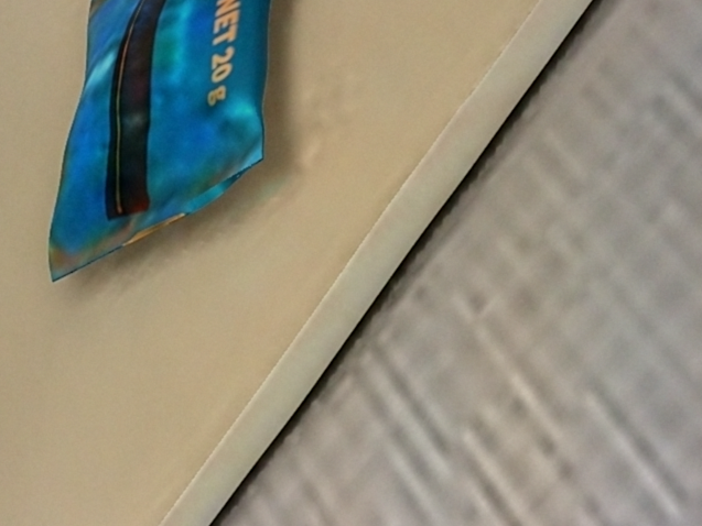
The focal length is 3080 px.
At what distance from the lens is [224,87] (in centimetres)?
71.0

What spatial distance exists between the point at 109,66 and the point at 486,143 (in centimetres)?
10.6

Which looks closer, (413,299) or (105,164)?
(413,299)

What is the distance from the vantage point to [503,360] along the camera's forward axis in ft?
2.13

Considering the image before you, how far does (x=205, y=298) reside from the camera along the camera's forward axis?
704mm

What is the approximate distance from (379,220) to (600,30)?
6.4cm

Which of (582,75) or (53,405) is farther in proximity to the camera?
(53,405)

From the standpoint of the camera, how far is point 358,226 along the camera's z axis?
2.233 feet

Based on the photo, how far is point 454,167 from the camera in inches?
26.80

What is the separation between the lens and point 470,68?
68.1cm

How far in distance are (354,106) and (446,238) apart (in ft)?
0.14

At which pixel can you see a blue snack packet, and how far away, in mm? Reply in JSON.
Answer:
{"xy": [198, 48], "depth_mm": 719}

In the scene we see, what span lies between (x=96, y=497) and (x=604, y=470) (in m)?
0.14

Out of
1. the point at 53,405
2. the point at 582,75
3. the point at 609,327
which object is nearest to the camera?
the point at 609,327

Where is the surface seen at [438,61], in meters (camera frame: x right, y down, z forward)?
(0.019, -0.045, 0.689)

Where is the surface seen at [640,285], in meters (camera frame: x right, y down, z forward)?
(0.060, 0.005, 0.634)

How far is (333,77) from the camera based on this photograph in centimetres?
71.1

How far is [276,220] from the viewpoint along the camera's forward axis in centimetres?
70.0
